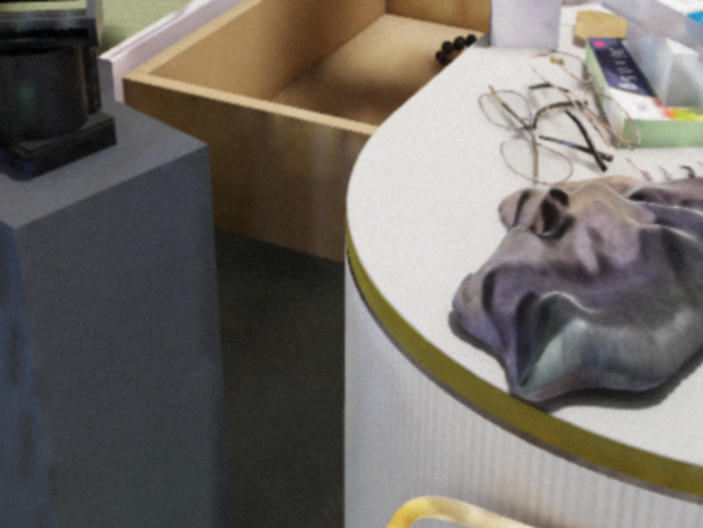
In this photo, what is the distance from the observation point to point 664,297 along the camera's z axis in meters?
0.667

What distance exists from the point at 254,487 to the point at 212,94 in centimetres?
43.3

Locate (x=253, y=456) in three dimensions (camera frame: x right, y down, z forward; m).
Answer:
(-0.091, 0.178, 1.358)

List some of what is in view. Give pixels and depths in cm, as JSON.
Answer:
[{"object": "crumpled dark scarf", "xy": [631, 312], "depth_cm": 65.7}, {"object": "wire rim eyeglasses", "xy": [599, 113], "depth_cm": 87.1}]

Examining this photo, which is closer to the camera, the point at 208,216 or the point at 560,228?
the point at 560,228

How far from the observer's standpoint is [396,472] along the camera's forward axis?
0.763m

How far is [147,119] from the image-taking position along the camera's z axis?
0.911m

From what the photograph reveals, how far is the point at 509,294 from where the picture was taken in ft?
2.240

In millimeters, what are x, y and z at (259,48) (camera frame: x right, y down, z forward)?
(-76, -179, 1205)

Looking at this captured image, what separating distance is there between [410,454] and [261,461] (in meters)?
0.624

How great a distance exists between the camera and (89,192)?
32.73 inches

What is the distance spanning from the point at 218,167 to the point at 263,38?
19.2 cm

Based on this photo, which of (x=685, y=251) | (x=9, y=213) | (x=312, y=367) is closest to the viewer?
(x=685, y=251)

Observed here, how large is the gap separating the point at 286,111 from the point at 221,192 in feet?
0.306

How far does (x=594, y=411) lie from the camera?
2.138 feet

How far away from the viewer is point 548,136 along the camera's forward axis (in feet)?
2.901

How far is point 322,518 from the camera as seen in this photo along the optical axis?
1.284 meters

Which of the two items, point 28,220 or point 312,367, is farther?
point 312,367
